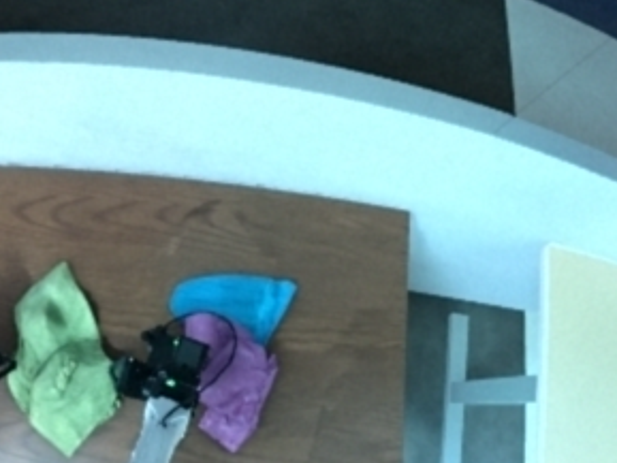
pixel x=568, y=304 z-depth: 46.1 inches
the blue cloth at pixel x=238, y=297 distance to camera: 40.8 inches
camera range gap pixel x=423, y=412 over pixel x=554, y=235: 22.7 inches
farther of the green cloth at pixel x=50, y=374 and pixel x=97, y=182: Pixel x=97, y=182
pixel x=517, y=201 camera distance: 41.5 inches
